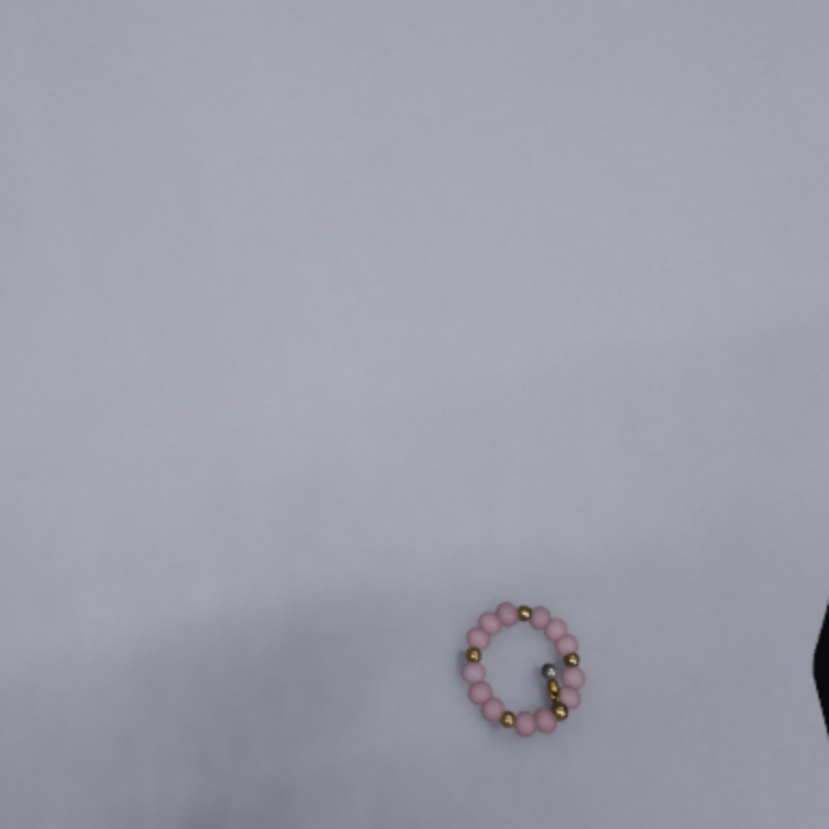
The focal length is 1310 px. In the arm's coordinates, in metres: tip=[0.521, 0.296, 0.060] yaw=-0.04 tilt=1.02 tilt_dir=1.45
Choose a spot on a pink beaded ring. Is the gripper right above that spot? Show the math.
Pink beaded ring: pixel (480, 690)
Going straight down, the gripper lands at: (212, 792)
Error right in the picture ≈ 0.053 m
Error up in the picture ≈ 0.019 m
Picture right, in the arm's axes = (cos(yaw), sin(yaw)) = (cos(-0.04), sin(-0.04)) = (0.999, -0.040)
Picture up, in the arm's axes = (-sin(yaw), cos(yaw)) = (0.040, 0.999)
Move = error right · picture right + error up · picture up = 0.053 · (0.999, -0.040) + 0.019 · (0.040, 0.999) = (0.054, 0.017) m
New position = tip + move = (0.521, 0.296) + (0.054, 0.017) = (0.575, 0.313) m
Distance to move = √(0.054² + 0.017²) = 0.057 m
Lined up (within 0.02 m)? 0.057 ≥ 0.02, so no
